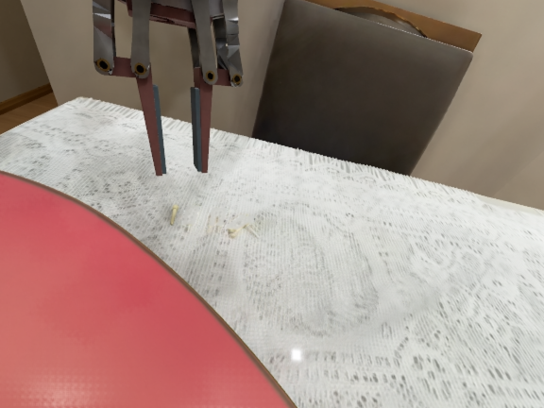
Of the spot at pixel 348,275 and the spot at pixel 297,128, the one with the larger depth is the spot at pixel 297,128.
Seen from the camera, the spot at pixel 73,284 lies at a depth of 9 cm.
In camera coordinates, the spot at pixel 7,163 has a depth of 29 cm.
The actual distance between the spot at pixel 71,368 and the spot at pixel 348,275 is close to 27 cm.
